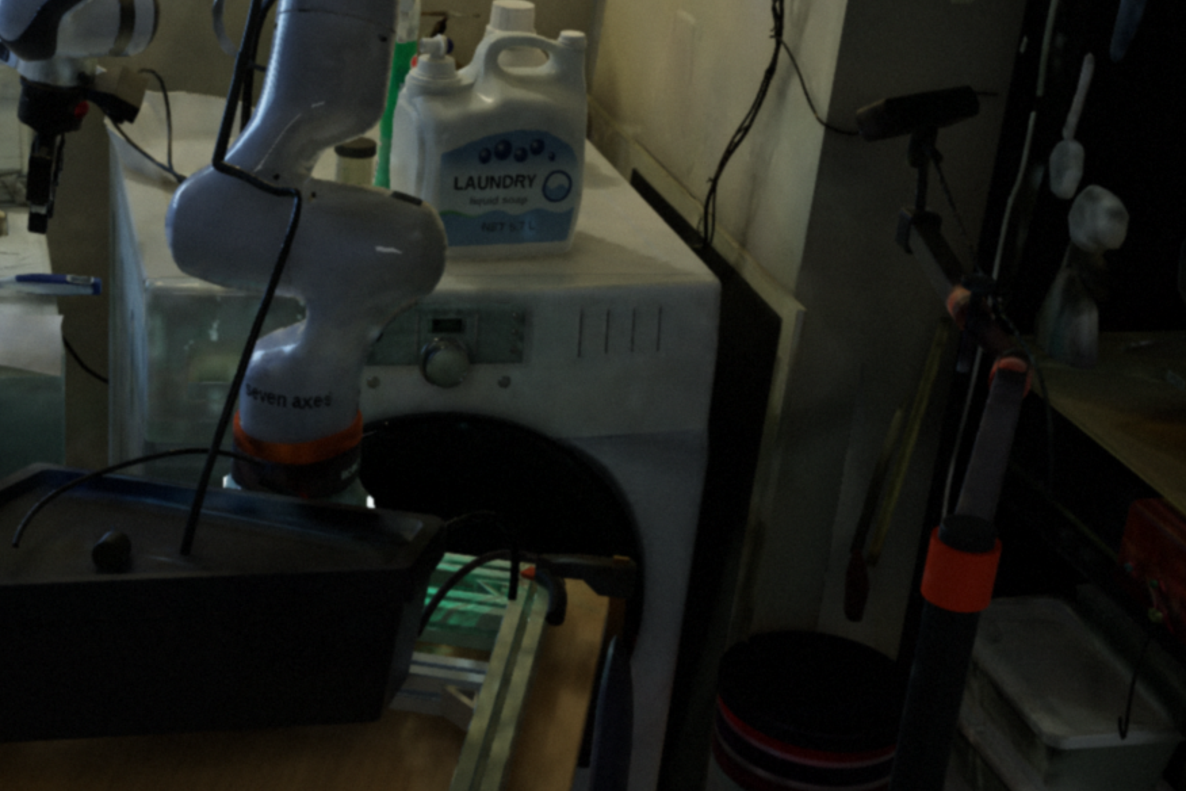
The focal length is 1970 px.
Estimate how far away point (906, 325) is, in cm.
249.5
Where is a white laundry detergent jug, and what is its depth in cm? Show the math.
Location: (516, 174)
Opposite edges: (488, 36), (488, 258)
Size in pixels = 258 - 36 = 222 px
Physical size ~ 26.1 cm
Distance = focal length * physical size / size in pixels = 1970 * 26.1 / 222 = 231.6 cm
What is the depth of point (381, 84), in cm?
175.2
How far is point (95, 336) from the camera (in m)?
3.200
